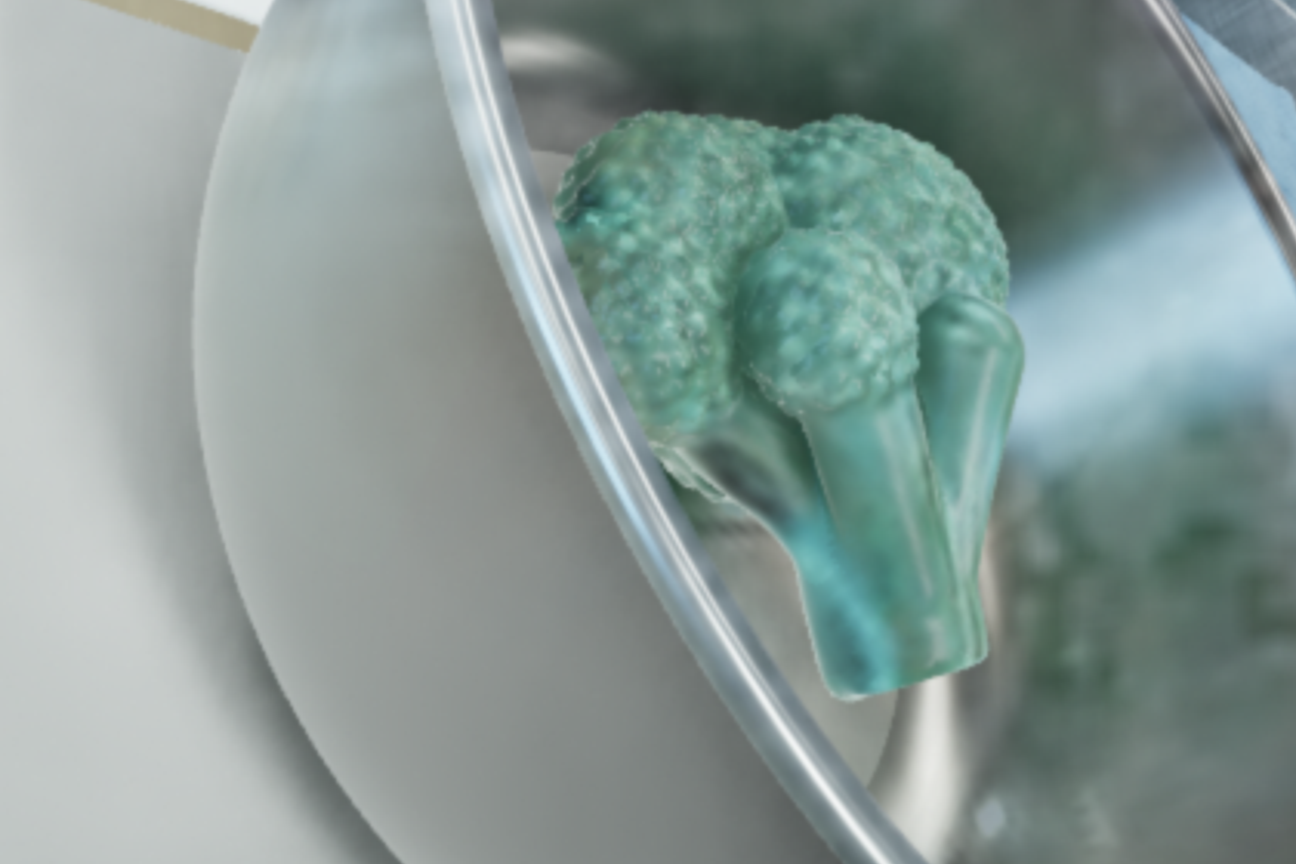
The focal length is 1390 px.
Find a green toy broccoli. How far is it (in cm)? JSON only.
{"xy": [708, 291], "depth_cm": 10.9}
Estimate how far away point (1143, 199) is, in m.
0.155
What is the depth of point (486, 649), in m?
0.066
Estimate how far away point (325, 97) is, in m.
0.071
